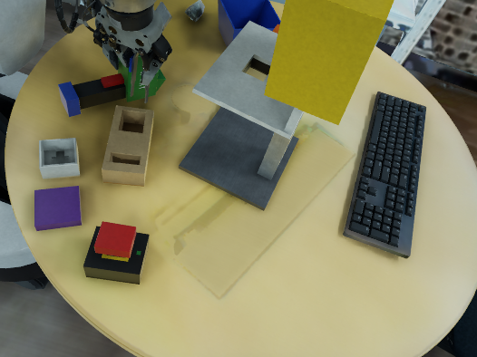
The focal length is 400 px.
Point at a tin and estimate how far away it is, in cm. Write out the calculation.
Pixel: (53, 159)
Edges: (57, 138), (60, 177)
Span in pixels = sqrt((60 - 57)^2 + (177 - 138)^2) = 39 px
Real span: about 6.7 cm
Depth = focal length * real span / span in pixels = 400 * 6.7 / 39 = 68.7 cm
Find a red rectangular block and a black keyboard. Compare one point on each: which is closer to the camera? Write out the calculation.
Red rectangular block: pixel (116, 240), depth: about 55.5 cm
Black keyboard: pixel (391, 141), depth: about 89.5 cm
Compare the depths: 55.5 < 89.5
Closer: red rectangular block
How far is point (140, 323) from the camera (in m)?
0.585
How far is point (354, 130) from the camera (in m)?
0.923
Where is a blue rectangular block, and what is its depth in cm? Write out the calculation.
Pixel: (69, 97)
Edges: (65, 82), (74, 115)
Span in pixels = sqrt((74 - 65)^2 + (115 - 82)^2) = 34 px
Real span: about 6.0 cm
Depth = focal length * real span / span in pixels = 400 * 6.0 / 34 = 70.6 cm
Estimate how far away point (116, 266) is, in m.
0.581
